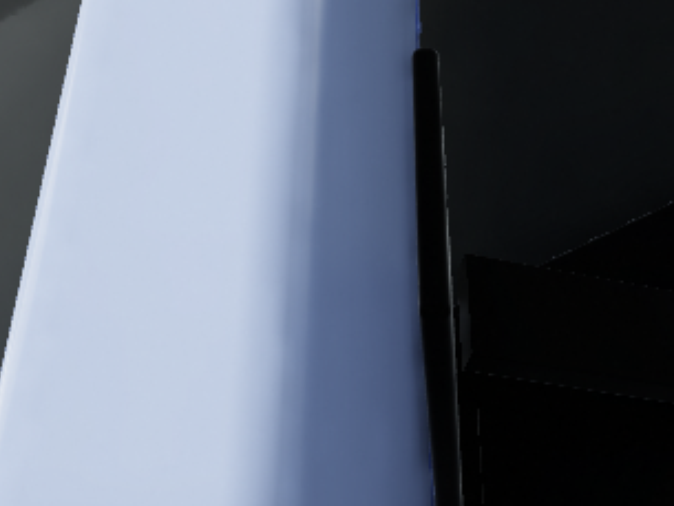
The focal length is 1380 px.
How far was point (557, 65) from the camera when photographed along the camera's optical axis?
32.3 cm

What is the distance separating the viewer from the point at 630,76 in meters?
0.304

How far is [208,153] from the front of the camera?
4.5 centimetres

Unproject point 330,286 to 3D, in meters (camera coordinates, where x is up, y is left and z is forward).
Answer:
(-0.001, 0.000, 0.052)

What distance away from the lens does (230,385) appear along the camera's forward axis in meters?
0.039

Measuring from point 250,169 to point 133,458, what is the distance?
1.1 centimetres

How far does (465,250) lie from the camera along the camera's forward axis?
0.309 m

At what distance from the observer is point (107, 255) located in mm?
43

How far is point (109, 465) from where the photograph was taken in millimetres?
38

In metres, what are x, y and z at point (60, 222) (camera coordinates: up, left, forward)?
(0.001, 0.008, 0.044)

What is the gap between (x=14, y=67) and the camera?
1.736 ft
